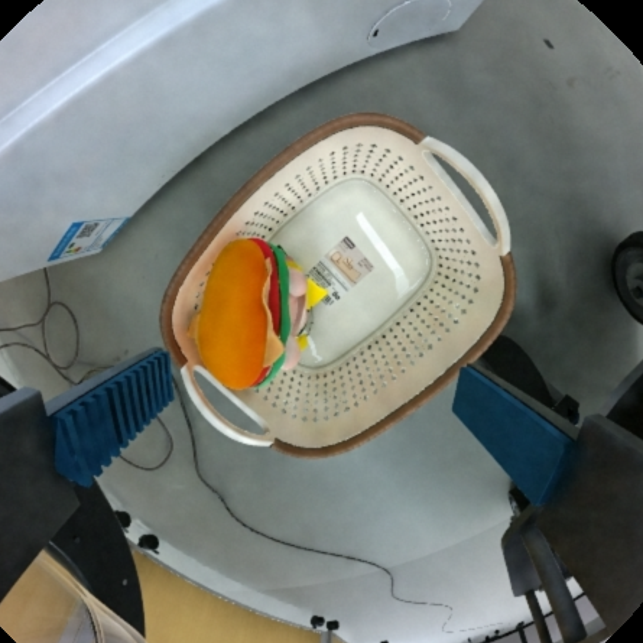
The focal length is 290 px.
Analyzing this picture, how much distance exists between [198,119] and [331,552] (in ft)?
2.851

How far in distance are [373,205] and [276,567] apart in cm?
90.1

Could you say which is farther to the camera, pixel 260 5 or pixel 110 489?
pixel 110 489

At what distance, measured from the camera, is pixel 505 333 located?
1.279 ft

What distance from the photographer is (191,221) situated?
347mm

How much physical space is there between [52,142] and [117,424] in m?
0.195

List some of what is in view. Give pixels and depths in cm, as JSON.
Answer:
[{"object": "cream laundry basket", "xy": [347, 237], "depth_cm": 34.4}]

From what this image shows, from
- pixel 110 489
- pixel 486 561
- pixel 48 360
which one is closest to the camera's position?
pixel 48 360

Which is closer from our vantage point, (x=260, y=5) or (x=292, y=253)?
(x=260, y=5)

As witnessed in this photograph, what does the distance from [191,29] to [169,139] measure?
133 mm

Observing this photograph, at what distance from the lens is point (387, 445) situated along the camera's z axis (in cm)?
45.6

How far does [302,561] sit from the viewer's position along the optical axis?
60.3cm

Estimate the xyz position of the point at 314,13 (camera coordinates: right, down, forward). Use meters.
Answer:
(-0.002, -0.238, 0.138)

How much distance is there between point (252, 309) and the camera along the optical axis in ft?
0.730

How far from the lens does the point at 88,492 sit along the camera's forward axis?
16.9cm

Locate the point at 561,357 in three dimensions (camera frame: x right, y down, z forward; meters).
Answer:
(0.430, 0.059, 0.402)

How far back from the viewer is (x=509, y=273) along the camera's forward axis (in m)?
0.211

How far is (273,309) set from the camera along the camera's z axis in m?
0.249
